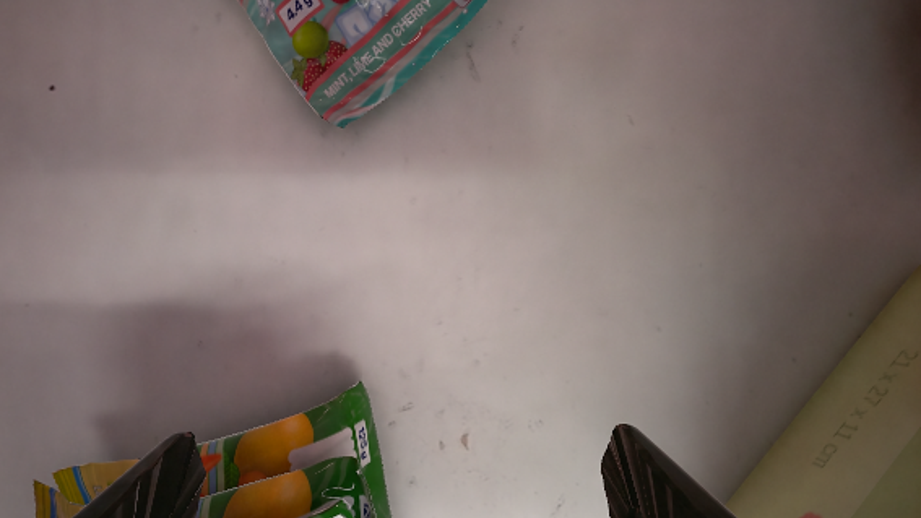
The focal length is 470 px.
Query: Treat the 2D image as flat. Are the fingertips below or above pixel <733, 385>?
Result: Below
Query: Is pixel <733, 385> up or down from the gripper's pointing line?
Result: Down
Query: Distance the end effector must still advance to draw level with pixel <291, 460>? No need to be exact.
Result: Approximately 7 centimeters
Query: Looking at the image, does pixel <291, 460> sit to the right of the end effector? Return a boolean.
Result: False
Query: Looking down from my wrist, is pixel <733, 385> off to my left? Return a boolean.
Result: False
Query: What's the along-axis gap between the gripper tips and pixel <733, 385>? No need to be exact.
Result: Approximately 11 centimeters
